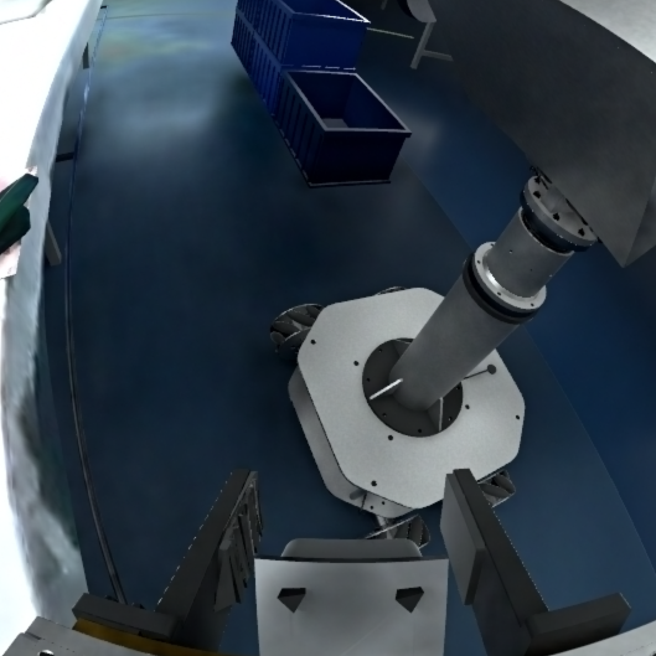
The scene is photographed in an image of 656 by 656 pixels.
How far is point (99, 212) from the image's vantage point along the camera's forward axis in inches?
54.83

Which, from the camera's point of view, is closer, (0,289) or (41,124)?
(0,289)

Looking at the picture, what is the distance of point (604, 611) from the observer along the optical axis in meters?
0.063

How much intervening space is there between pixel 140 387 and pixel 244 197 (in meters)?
0.884

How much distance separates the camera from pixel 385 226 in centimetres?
168.6

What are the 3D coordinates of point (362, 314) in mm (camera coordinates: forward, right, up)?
(1011, 86, 34)

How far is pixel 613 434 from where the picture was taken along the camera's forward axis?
4.454 feet

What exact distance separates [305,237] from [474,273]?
3.422 feet

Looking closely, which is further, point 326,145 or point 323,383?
point 326,145

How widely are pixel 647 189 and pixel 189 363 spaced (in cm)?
116.7

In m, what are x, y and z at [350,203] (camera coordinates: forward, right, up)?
(1.716, 0.094, 0.534)

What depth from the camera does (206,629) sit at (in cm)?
8.8

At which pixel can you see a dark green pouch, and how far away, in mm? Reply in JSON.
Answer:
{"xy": [6, 210], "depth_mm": 380}

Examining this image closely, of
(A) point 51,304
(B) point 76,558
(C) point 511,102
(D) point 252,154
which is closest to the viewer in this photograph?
(C) point 511,102

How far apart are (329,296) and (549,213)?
3.306 ft

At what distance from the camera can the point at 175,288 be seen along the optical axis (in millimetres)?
1295

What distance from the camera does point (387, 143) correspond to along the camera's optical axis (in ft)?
5.417

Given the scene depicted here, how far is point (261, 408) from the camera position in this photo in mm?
1147
